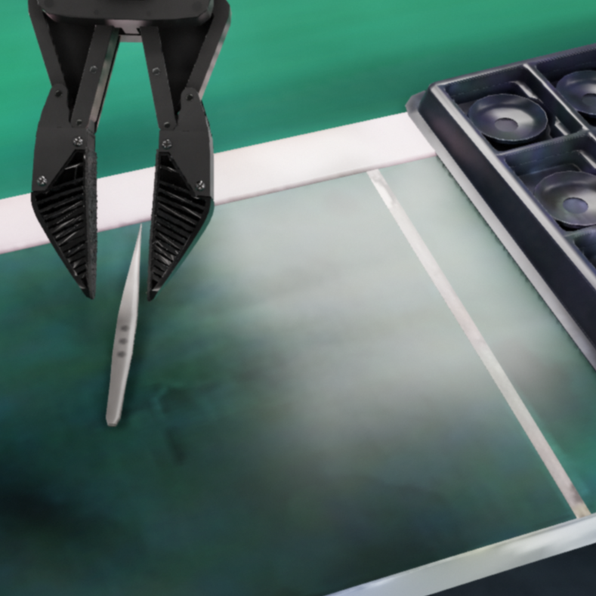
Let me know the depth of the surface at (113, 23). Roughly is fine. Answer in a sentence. Seen from the camera, the surface at (113, 23) lies at a depth of 23 in.
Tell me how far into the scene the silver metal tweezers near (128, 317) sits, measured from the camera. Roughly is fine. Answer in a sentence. The silver metal tweezers near (128, 317) sit 24 in from the camera.
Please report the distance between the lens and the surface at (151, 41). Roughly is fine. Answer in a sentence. From the viewpoint of this photo, the surface at (151, 41) is 23 in away.
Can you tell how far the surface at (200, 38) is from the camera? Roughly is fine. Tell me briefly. The depth of the surface at (200, 38) is 24 in.
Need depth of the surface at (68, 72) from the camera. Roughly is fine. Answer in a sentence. The camera sees the surface at (68, 72) at a depth of 24 in.
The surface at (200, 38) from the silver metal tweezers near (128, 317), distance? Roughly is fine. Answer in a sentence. The silver metal tweezers near (128, 317) lie at a distance from the surface at (200, 38) of about 5 in.
